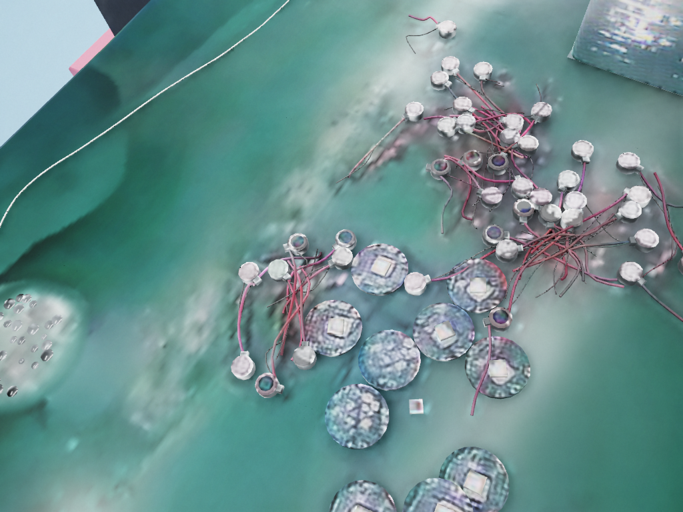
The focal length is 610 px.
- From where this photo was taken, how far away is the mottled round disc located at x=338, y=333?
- Somewhere near 213 millimeters.
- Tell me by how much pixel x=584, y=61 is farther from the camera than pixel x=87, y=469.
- 55 millimeters behind.
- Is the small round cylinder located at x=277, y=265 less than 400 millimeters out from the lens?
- yes
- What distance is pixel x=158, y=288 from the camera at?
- Close to 235 millimeters.
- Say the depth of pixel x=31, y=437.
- I'd estimate 213 millimeters.
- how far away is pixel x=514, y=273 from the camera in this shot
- The depth is 215 millimeters.
